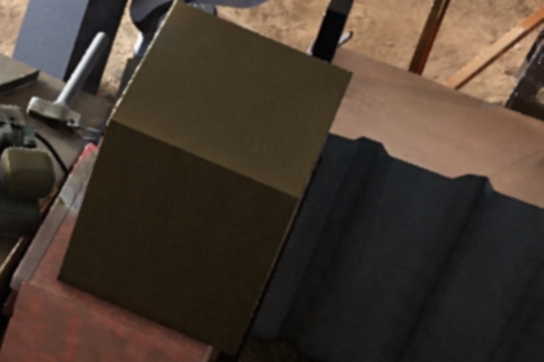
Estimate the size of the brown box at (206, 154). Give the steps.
Actual size ≈ 50.9 cm
Edges: (140, 316), (257, 33)
Size in the image = √((257 - 140)² + (316 - 33)²) = 306 px
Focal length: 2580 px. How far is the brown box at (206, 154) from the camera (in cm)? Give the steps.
Depth = focal length · actual size / size in the image = 2580 · 50.9 / 306 = 429.2 cm
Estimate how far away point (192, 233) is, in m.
4.135
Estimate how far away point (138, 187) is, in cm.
411.3
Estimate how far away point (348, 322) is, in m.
4.866
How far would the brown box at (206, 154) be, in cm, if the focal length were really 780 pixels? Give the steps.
Depth = focal length · actual size / size in the image = 780 · 50.9 / 306 = 129.7 cm
